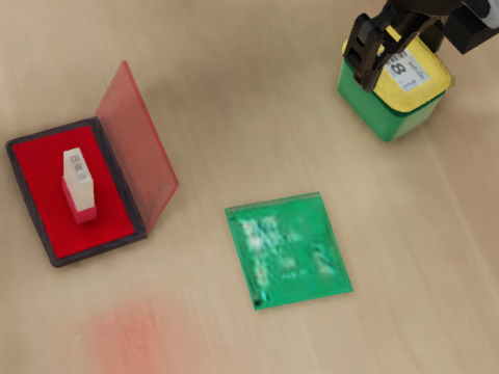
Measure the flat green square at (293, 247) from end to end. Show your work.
Actual size ≈ 9.0 cm
Edges: (240, 264), (334, 235)
Size in the image = √((334 − 240)² + (264 − 235)²) = 98 px
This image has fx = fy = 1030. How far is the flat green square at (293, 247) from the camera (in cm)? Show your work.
Distance = focal length × actual size / size in the image = 1030 × 9.0 / 98 = 94.6 cm
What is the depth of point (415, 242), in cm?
93.9
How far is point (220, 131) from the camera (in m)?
0.955
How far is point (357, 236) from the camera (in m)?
0.930
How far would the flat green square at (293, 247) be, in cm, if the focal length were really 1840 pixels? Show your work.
Distance = focal length × actual size / size in the image = 1840 × 9.0 / 98 = 169.0 cm
